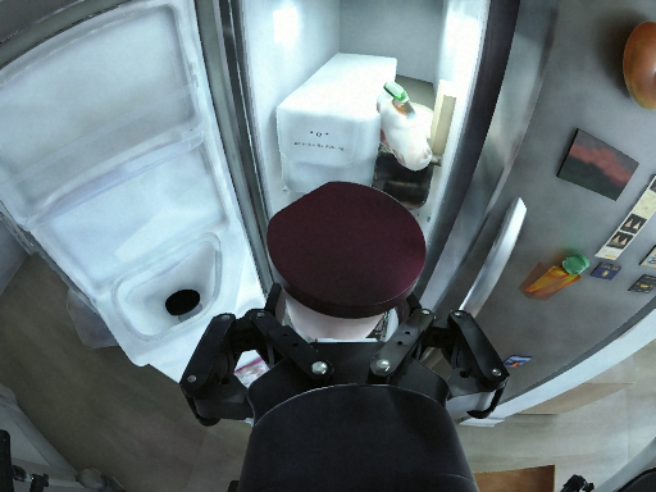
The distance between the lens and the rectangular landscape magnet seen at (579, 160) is 8.8in.
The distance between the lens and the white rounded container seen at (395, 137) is 18.2in.
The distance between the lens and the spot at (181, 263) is 18.8in.
